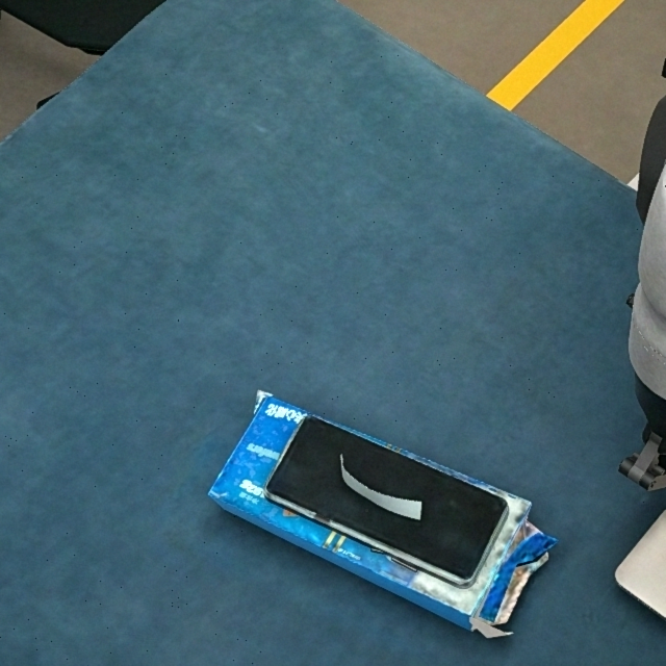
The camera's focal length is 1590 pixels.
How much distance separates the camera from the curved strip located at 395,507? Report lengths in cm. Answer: 112
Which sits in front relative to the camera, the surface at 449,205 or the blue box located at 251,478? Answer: blue box located at 251,478
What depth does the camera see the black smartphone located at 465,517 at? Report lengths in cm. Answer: 113
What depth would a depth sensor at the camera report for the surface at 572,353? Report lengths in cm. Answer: 125
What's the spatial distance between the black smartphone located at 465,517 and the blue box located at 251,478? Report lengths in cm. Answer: 16
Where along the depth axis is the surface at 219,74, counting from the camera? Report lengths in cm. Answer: 141
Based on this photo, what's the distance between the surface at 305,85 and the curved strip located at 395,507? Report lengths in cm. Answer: 44
